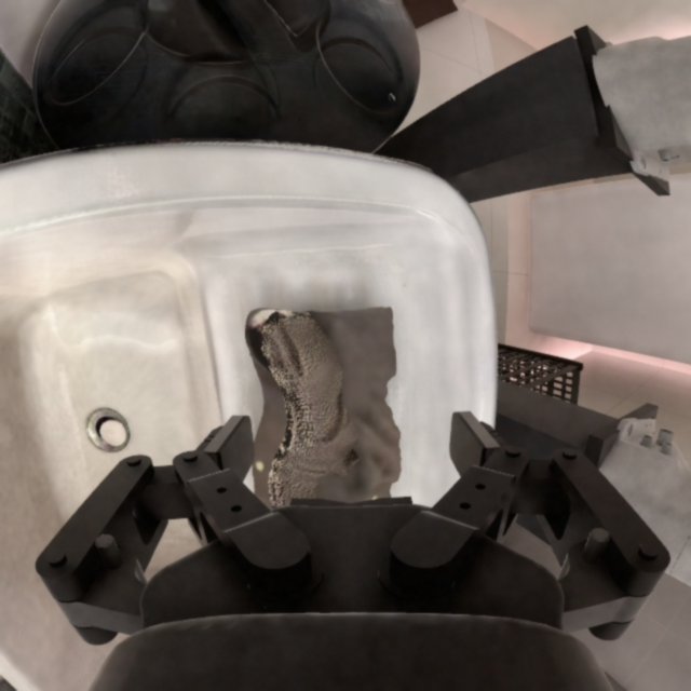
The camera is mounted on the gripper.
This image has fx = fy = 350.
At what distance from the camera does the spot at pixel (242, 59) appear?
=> 254 mm
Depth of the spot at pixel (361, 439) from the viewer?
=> 211 mm
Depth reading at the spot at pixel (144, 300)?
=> 376 mm
